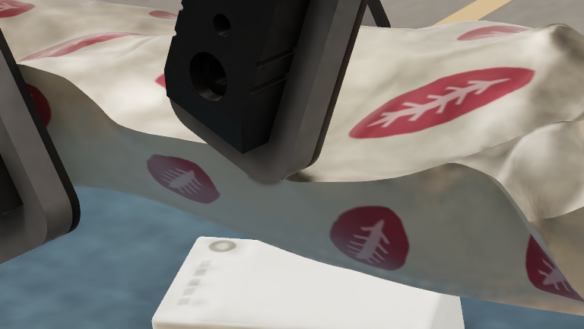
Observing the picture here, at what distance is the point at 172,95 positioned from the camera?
1.014 feet

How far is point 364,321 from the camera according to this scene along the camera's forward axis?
1.971 ft

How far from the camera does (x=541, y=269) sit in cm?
31.2

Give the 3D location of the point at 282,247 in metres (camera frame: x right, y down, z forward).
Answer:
(-0.001, 0.012, 0.355)

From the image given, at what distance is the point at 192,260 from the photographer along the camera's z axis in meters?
0.639

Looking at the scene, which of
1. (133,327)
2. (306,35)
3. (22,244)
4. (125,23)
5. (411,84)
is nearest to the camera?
(306,35)

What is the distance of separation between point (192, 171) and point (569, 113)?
0.054m

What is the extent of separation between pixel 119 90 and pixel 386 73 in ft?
0.128

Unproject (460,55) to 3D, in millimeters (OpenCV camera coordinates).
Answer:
(23, -15, 331)

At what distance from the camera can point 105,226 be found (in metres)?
0.725

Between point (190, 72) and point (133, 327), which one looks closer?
point (190, 72)

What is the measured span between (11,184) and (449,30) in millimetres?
68

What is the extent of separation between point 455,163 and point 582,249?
1.9 cm

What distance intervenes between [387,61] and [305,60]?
0.130ft

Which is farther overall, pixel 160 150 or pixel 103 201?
pixel 103 201

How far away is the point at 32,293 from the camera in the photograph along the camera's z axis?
683 millimetres

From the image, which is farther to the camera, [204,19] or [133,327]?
[133,327]

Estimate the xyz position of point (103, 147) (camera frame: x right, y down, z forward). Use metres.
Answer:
(-0.028, -0.003, 0.356)

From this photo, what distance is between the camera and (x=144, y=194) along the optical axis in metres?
0.367

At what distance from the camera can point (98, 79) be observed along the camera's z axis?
345mm

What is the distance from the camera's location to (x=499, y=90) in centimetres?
32.1

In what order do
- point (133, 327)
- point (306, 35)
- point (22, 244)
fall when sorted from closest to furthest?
point (306, 35) < point (22, 244) < point (133, 327)
